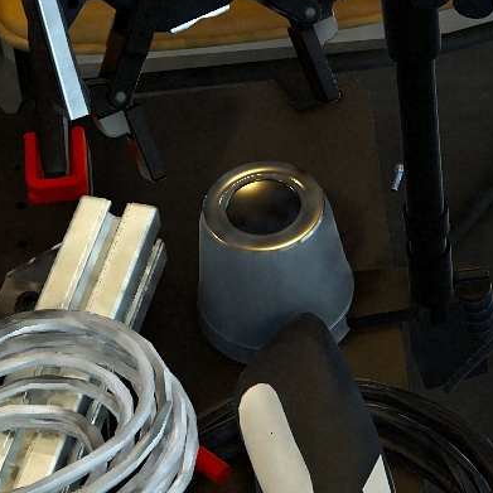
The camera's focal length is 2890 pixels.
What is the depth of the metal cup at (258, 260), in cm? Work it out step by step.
Actual size ≈ 6.8 cm
Edge pixels: (199, 275), (340, 241)
Size in pixels = √((340 − 199)² + (275 − 241)²) = 145 px
Depth = focal length × actual size ÷ size in pixels = 2890 × 6.8 ÷ 145 = 135.5 cm
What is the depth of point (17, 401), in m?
1.303
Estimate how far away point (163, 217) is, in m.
1.433
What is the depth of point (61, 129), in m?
1.435
